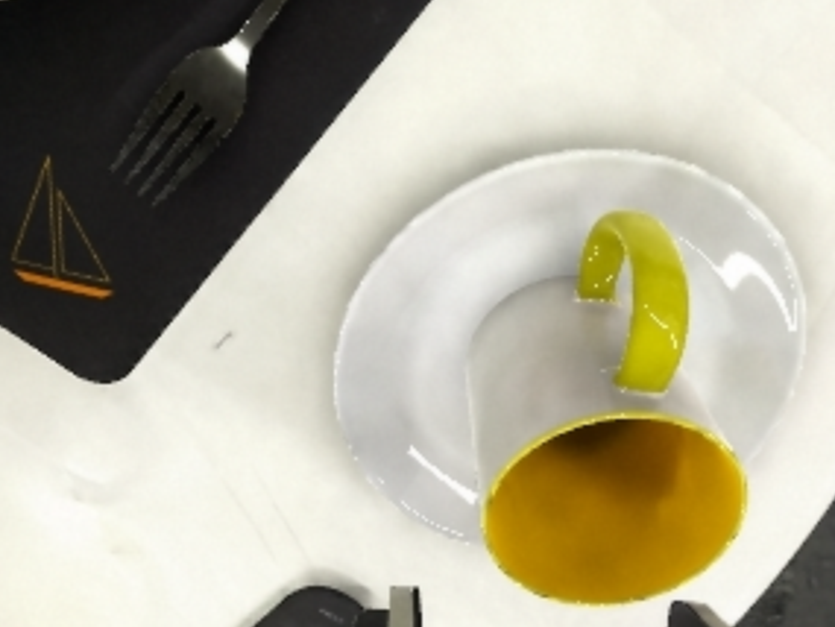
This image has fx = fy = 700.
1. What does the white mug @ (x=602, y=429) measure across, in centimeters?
approximately 7.2 centimetres
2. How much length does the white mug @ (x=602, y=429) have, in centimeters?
approximately 12.2 centimetres
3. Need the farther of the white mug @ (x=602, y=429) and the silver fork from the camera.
the white mug
